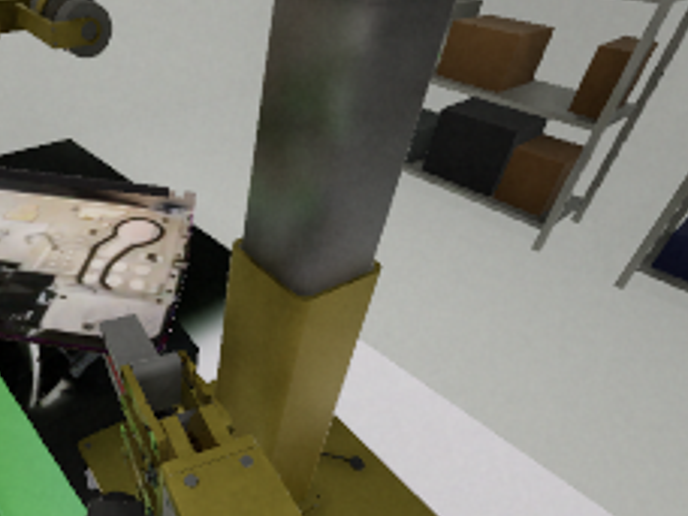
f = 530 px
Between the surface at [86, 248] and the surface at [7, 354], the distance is 70.2 centimeters.
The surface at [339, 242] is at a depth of 61.0 centimeters.
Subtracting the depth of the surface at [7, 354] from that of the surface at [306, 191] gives -29.0 centimeters.
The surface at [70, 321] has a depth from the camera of 28.2 centimeters.
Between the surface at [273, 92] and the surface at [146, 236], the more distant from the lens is the surface at [273, 92].
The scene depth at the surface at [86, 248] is 34.2 centimeters.
